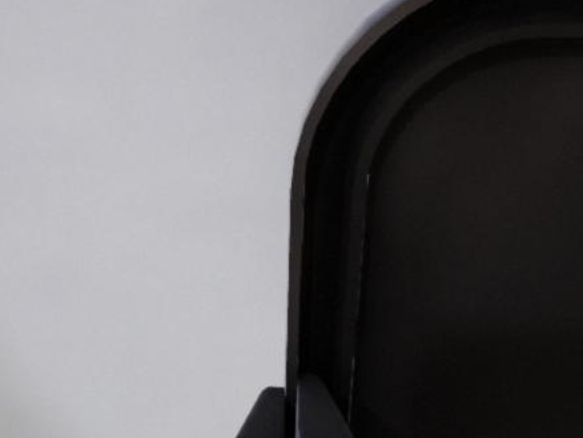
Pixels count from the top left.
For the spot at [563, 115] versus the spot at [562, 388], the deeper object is the spot at [562, 388].
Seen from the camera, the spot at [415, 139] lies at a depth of 8.9 cm.
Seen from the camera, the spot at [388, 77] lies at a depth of 8.5 cm.
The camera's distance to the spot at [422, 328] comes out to 10.4 cm.
